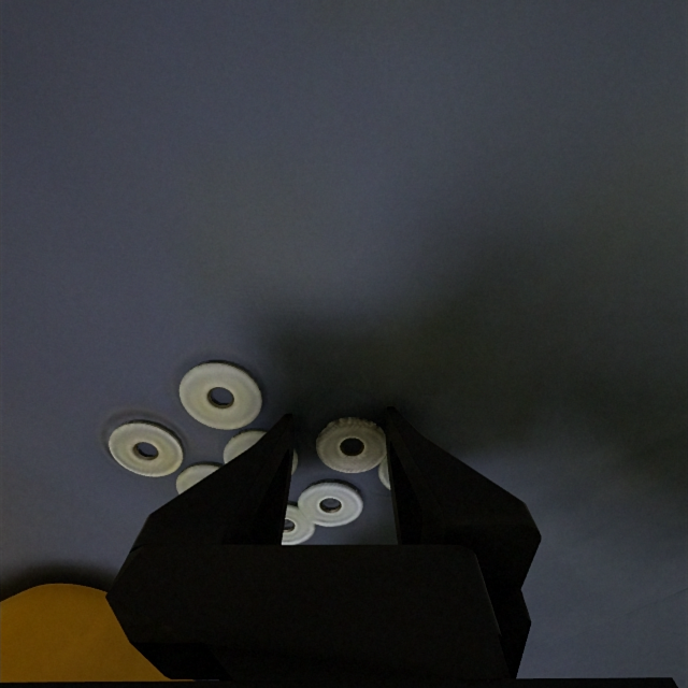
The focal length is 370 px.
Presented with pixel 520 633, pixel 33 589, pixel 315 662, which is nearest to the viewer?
pixel 315 662

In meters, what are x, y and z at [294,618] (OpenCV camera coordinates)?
(-0.009, 0.049, 0.066)

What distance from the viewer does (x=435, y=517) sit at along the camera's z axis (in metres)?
0.083

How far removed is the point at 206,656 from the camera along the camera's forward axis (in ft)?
0.283

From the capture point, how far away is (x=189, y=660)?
87 millimetres

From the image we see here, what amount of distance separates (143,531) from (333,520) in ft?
0.394

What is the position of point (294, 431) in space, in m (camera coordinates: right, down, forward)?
(-0.021, 0.037, 0.156)

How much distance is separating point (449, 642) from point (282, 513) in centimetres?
8.3

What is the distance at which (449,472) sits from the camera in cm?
9.4

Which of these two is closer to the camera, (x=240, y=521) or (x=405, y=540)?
(x=240, y=521)

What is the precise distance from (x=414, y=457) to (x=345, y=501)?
86 mm

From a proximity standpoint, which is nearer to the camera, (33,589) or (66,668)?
(66,668)

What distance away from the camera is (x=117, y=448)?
0.161m

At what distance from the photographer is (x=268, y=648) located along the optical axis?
6.2cm

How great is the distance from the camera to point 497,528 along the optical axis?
0.247 feet

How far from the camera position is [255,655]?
2.41 inches

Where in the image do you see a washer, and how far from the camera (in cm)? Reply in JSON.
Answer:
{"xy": [337, 432], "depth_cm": 15.6}

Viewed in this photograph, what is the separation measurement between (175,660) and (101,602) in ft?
0.546
